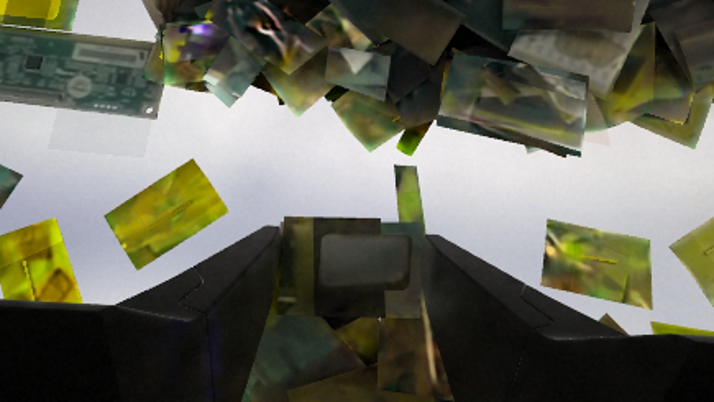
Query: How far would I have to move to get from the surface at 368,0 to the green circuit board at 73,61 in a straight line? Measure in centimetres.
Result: About 12.8 centimeters, straight-line.
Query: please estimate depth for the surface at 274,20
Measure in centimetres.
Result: Its depth is about 14.0 centimeters.
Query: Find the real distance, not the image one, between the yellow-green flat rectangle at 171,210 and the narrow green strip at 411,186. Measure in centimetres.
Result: Around 9.6 centimeters, point to point.
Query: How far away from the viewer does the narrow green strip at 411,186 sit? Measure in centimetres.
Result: About 15.9 centimeters.
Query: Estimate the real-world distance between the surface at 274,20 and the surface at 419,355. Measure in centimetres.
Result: roughly 12.7 centimeters
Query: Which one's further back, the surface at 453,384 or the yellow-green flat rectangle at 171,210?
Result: the yellow-green flat rectangle at 171,210
